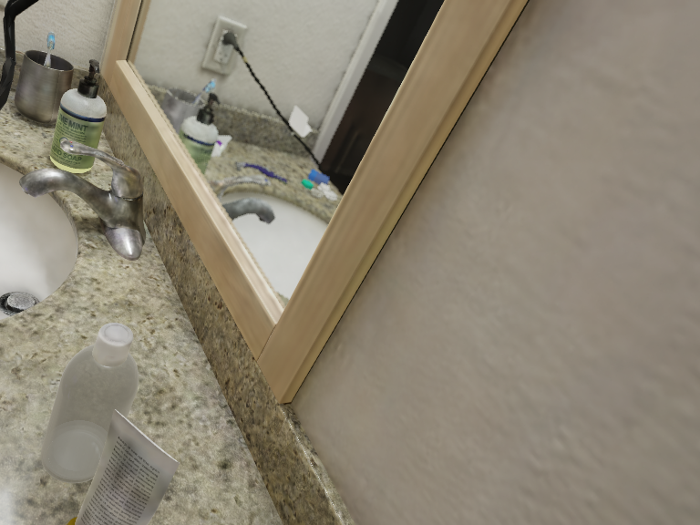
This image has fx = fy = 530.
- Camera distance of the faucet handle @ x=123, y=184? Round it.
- Around 73 cm.
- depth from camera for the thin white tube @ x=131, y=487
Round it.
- The thin white tube @ x=131, y=487 sits about 36 cm away.
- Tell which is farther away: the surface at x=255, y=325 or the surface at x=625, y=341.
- The surface at x=255, y=325.
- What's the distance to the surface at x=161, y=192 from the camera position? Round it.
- Roughly 79 cm from the viewpoint.
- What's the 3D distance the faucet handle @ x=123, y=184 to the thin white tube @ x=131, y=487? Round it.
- Estimated: 49 cm.
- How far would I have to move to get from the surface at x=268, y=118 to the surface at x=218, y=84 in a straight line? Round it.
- About 15 cm apart.
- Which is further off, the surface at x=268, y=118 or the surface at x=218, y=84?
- The more distant is the surface at x=218, y=84.
